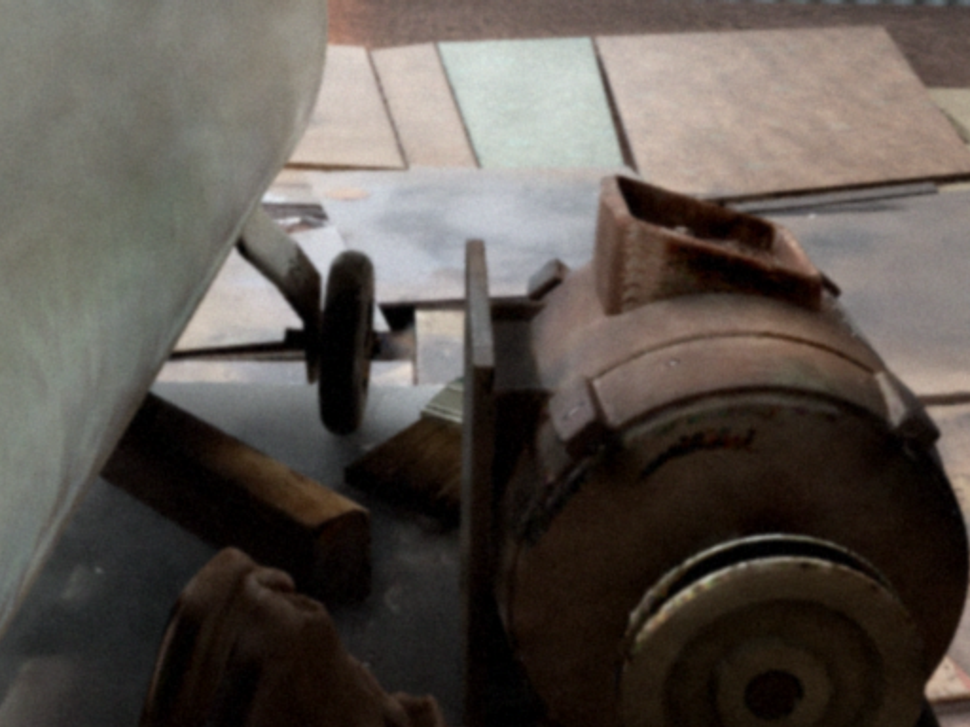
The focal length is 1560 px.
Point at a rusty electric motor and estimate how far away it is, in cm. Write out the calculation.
Pixel: (628, 572)
Edge pixels: (460, 490), (958, 500)
Apparent size = sqrt((958 - 460)^2 + (500 - 490)^2) = 498 px
Actual size ≈ 17.9 cm
Distance from the camera = focal length * actual size / apparent size = 1560 * 17.9 / 498 = 56.1 cm
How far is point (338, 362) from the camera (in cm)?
84.2
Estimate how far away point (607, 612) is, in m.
0.57
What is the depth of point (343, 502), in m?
0.73
